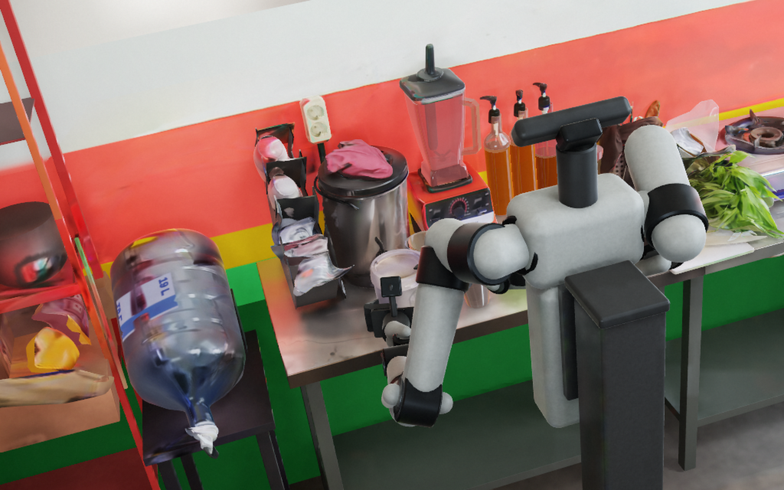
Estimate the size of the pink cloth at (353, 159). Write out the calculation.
Physical span ≈ 14.6 cm
Endpoints: (324, 159), (385, 159)
Span in the image = 385 - 324 = 61 px
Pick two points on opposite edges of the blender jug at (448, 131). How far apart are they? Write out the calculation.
Physical span ≈ 16.4 cm
Endpoints: (416, 139), (480, 125)
Span in the image = √((480 - 416)² + (139 - 125)²) = 66 px
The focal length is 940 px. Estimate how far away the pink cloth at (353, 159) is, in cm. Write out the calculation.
Depth = focal length · physical span / span in the image = 940 · 14.6 / 61 = 225.0 cm
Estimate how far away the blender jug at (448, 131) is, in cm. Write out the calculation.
Depth = focal length · physical span / span in the image = 940 · 16.4 / 66 = 233.6 cm
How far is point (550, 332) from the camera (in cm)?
149.3
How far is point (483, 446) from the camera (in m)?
2.637
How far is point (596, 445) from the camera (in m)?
1.484
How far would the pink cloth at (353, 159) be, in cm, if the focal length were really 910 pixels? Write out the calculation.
Depth = focal length · physical span / span in the image = 910 · 14.6 / 61 = 217.8 cm
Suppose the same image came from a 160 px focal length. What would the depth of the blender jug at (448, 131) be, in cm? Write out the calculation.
Depth = focal length · physical span / span in the image = 160 · 16.4 / 66 = 39.8 cm
